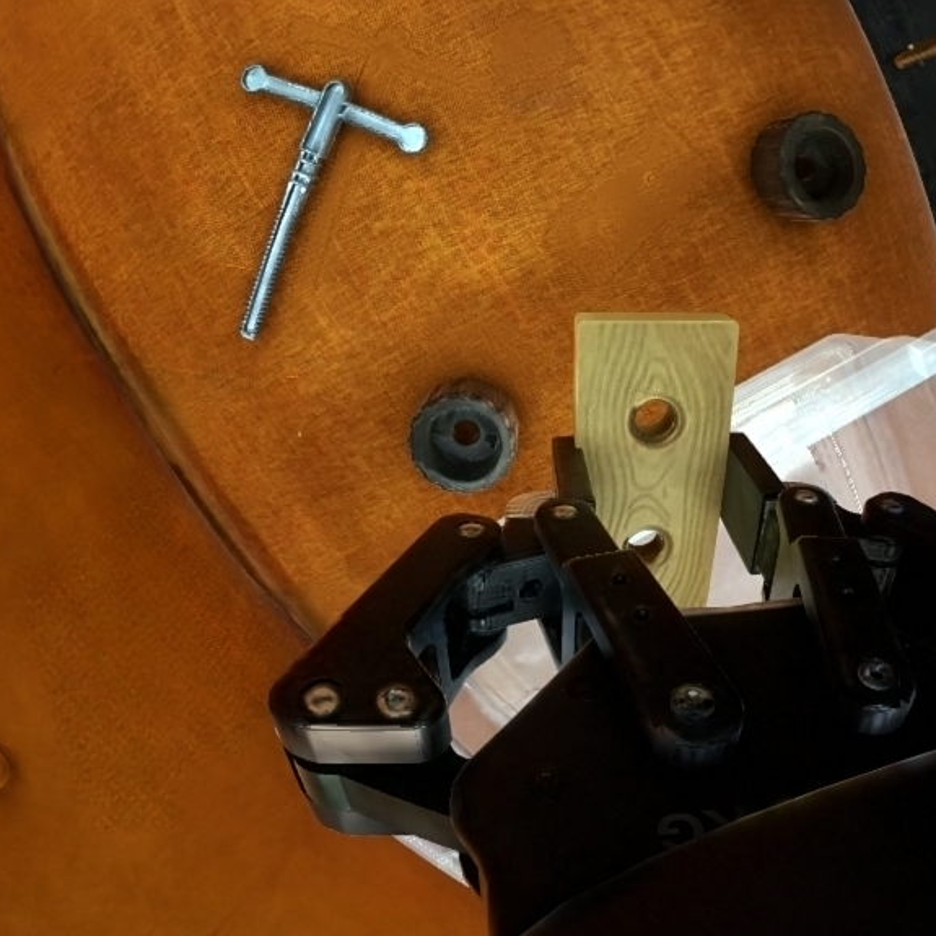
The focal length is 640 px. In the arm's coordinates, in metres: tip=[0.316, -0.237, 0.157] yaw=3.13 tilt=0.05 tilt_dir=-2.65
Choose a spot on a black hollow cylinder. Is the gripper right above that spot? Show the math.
Black hollow cylinder: at (775, 150)
Where the gripper would land: (567, 324)
Gap right in the image ≈ 0.104 m
Gap up in the image ≈ 0.098 m
Image right, in the arm's axes = (cos(yaw), sin(yaw)) = (cos(3.13), sin(3.13)) = (-1.000, 0.012)
Image up, in the arm's axes = (-sin(yaw), cos(yaw)) = (-0.012, -1.000)
Move = gap right * image right + gap up * image up = 0.104 * (-1.000, 0.012) + 0.098 * (-0.012, -1.000) = (-0.105, -0.097) m
New position = tip + move = (0.316, -0.237) + (-0.105, -0.097) = (0.211, -0.334) m
Length of the move = sqrt((-0.105)^2 + (-0.097)^2) = 0.143 m
Lined up (within 0.02 m)? 0.143 >= 0.02, so no
